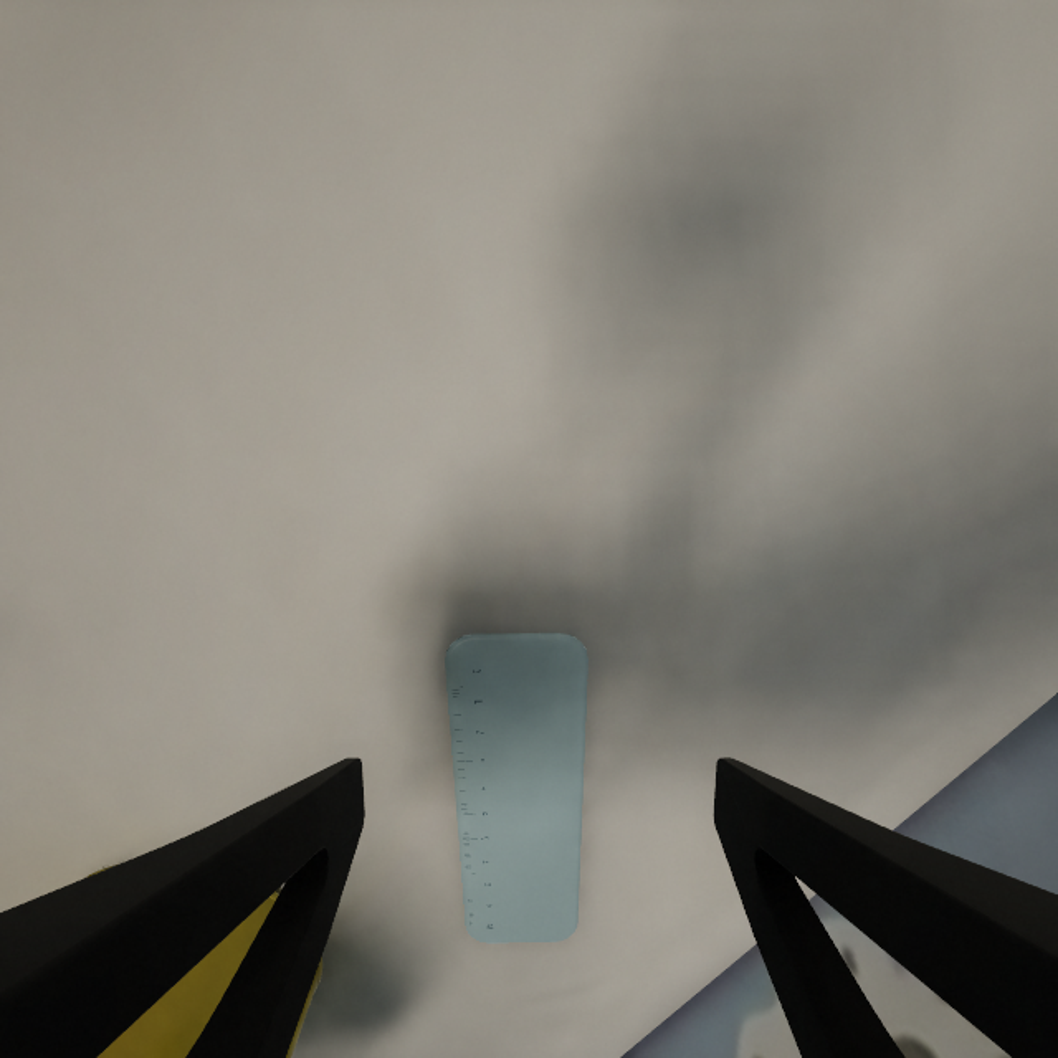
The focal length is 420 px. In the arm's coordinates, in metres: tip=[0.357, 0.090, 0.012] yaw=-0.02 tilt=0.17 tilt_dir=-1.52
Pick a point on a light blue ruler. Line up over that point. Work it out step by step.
Light blue ruler: at (538, 739)
Where the gripper would land: (535, 685)
Gap right in the image ~ 0.000 m
Gap up in the image ~ -0.018 m
Image right, in the arm's axes = (cos(yaw), sin(yaw)) = (cos(-0.02), sin(-0.02)) = (1.000, -0.020)
Image up, in the arm's axes = (-sin(yaw), cos(yaw)) = (0.020, 1.000)
Move = gap right * image right + gap up * image up = 0.000 * (1.000, -0.020) + (-0.018) * (0.020, 1.000) = (0.000, -0.018) m
New position = tip + move = (0.357, 0.090) + (0.000, -0.018) = (0.357, 0.072) m
Length of the move = sqrt(0.000**2 + (-0.018)**2) = 0.018 m
Already lined up (within 0.02 m)? 0.018 < 0.02, so yes
